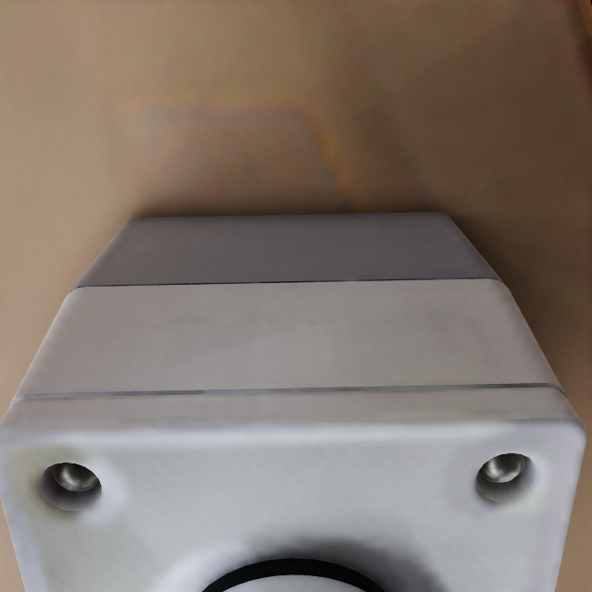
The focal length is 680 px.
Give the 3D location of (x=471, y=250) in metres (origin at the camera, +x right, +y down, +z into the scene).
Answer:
(0.031, -0.008, 0.121)

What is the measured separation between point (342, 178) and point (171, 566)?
0.275 ft

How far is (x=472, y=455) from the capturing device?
3.13 inches

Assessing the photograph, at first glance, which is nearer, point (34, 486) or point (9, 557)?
point (34, 486)

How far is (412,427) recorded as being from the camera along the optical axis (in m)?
0.078

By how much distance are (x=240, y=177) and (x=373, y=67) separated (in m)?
0.034

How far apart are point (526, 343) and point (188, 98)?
81 millimetres

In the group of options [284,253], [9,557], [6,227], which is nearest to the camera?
[284,253]

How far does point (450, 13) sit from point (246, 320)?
7.3 cm

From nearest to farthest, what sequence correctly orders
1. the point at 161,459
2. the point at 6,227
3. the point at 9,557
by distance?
the point at 161,459
the point at 6,227
the point at 9,557

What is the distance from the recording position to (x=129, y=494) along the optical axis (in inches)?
3.20

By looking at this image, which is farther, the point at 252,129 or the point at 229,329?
the point at 252,129

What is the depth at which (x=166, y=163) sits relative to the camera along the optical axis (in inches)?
5.47

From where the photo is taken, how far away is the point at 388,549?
8.6cm

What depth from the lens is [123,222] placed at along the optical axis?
144 millimetres

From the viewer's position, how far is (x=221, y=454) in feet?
0.259

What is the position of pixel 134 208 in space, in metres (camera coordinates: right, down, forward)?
(-0.034, -0.018, 0.143)

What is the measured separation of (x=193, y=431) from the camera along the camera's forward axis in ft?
0.255

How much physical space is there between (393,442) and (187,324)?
36mm

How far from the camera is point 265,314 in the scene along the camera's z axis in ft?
0.328

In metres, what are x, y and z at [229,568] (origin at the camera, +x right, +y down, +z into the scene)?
(-0.008, 0.035, 0.087)

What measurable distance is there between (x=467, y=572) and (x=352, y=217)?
0.244 ft

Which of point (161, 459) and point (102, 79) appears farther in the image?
point (102, 79)
